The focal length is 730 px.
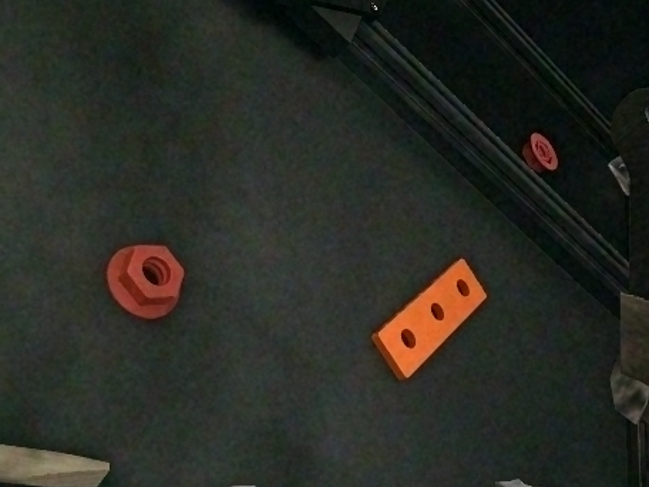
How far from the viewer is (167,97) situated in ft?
1.227

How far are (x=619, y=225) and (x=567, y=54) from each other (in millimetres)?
163

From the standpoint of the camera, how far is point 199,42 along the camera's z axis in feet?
1.339

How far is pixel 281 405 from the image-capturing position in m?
0.336

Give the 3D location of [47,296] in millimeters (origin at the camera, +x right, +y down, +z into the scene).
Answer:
(-109, 21, 286)

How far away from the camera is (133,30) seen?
37.9 cm

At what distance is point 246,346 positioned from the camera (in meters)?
0.338

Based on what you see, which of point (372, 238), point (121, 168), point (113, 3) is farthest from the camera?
point (372, 238)

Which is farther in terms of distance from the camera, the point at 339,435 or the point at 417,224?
the point at 417,224

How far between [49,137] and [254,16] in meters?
0.178

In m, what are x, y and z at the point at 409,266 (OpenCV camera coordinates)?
(0.051, 0.014, 0.443)

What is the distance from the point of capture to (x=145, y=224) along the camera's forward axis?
13.05 inches

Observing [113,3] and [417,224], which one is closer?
[113,3]

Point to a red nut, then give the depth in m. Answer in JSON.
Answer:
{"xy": [121, 274], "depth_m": 0.303}

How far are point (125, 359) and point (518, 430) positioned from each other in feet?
0.847

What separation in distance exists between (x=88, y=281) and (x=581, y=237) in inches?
15.79

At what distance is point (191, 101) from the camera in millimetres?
384

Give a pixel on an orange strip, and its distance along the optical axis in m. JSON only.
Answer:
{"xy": [431, 335], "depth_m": 0.419}

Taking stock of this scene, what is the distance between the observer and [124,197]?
0.330m
